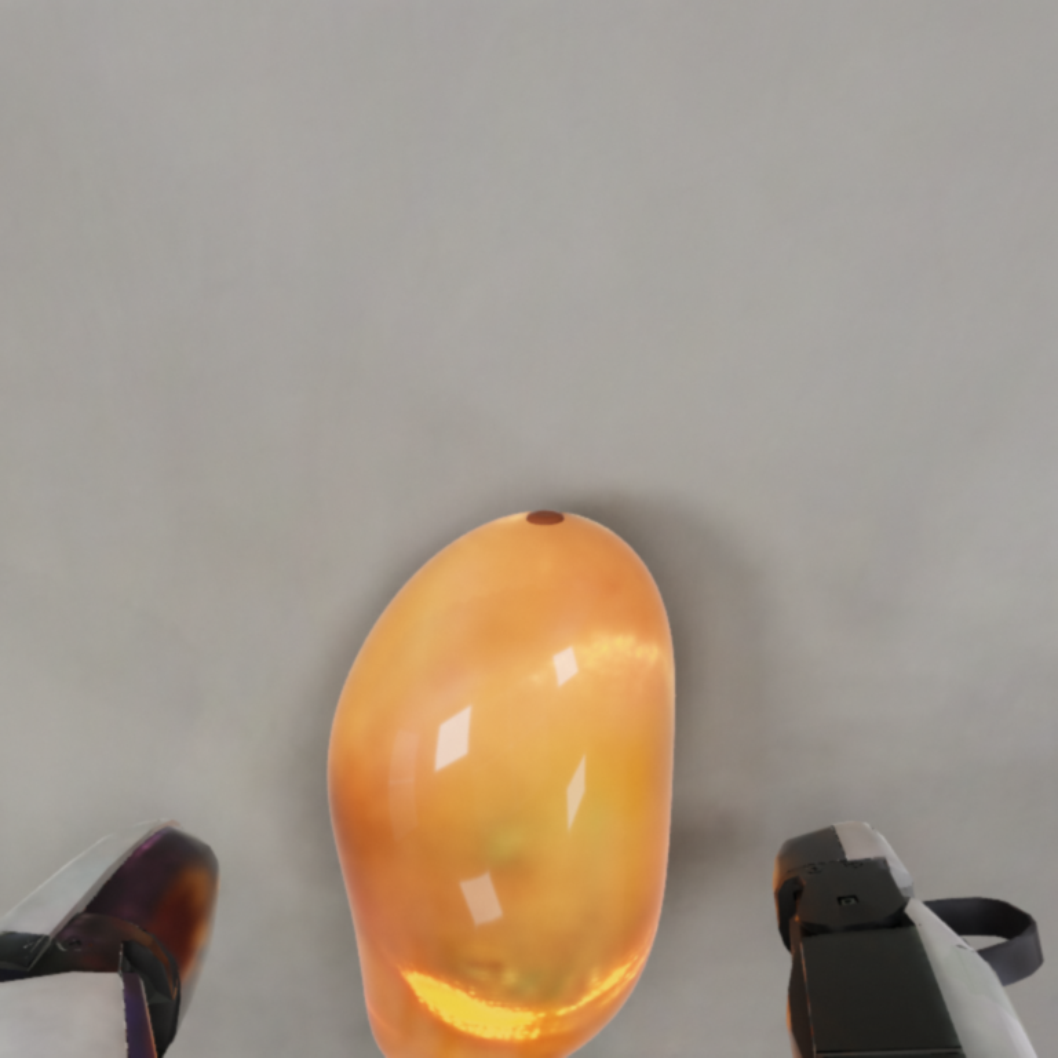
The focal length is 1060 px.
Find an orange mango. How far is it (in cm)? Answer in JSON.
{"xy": [491, 670], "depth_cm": 17.8}
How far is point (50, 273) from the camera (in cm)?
22.7
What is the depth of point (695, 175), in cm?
20.0
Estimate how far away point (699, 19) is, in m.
0.193
